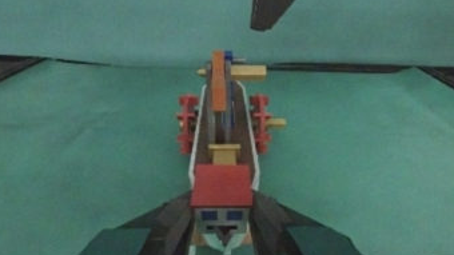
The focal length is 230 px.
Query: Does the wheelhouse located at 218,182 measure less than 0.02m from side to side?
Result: Nope
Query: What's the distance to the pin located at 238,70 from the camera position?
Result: Approximately 17.2cm
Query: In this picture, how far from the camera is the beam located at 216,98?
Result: Approximately 12.7cm
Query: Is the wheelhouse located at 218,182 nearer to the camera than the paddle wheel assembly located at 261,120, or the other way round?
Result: The wheelhouse
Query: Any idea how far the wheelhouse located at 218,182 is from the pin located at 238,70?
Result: Approximately 8.4cm
